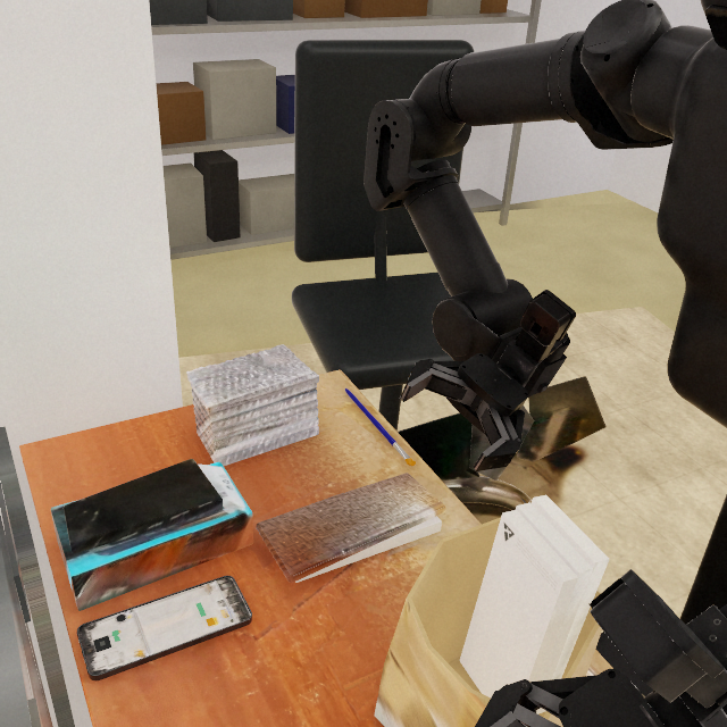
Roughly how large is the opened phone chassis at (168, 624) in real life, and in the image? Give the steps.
Actual span ≈ 16.0 cm
Edge pixels: (83, 654), (245, 599)
Span in the image = √((245 - 83)² + (654 - 599)²) = 171 px
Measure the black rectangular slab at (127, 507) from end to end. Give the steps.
Actual span ≈ 15.2 cm
Edge pixels: (67, 525), (211, 483)
Span in the image = √((211 - 67)² + (525 - 483)²) = 150 px
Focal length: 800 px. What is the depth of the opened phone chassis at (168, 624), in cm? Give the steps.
Depth = focal length × actual span / span in the image = 800 × 16.0 / 171 = 74.9 cm
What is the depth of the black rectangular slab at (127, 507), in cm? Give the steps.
Depth = focal length × actual span / span in the image = 800 × 15.2 / 150 = 81.1 cm
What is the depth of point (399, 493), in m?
0.935
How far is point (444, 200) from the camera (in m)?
1.017
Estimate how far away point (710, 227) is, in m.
0.700
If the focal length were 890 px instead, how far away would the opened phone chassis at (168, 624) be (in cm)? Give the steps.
Depth = focal length × actual span / span in the image = 890 × 16.0 / 171 = 83.3 cm
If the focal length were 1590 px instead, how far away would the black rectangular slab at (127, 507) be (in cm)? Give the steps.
Depth = focal length × actual span / span in the image = 1590 × 15.2 / 150 = 161.1 cm
